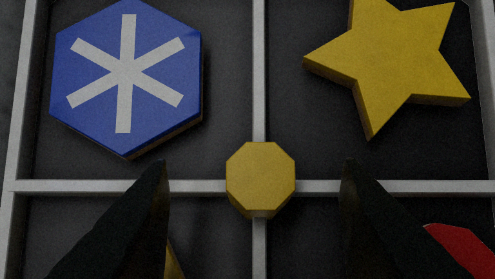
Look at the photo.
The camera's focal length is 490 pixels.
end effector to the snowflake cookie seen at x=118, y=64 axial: 30 mm
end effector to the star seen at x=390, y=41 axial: 34 mm
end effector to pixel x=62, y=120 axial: 20 mm
